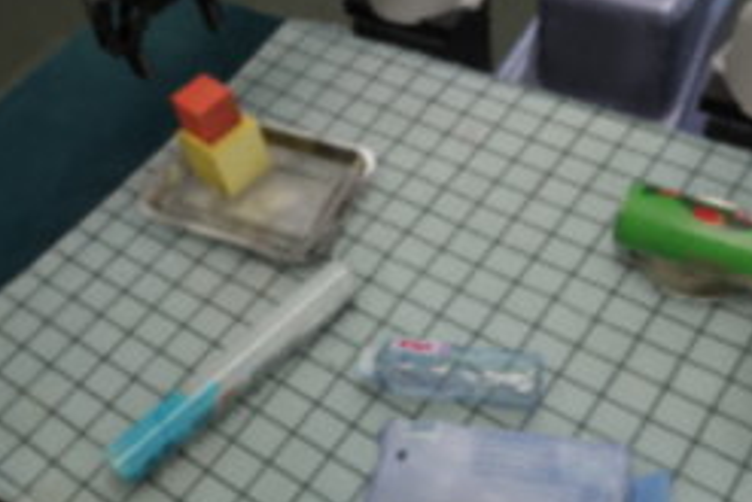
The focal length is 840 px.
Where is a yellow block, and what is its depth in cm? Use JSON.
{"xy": [232, 168], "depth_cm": 97.3}
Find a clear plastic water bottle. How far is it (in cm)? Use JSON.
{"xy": [424, 360], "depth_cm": 78.1}
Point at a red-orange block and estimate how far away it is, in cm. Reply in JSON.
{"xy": [202, 111], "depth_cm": 91.3}
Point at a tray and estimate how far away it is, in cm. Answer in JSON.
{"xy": [287, 196], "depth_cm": 98.9}
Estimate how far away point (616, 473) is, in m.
0.648
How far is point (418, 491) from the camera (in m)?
0.659
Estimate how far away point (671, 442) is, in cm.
76.5
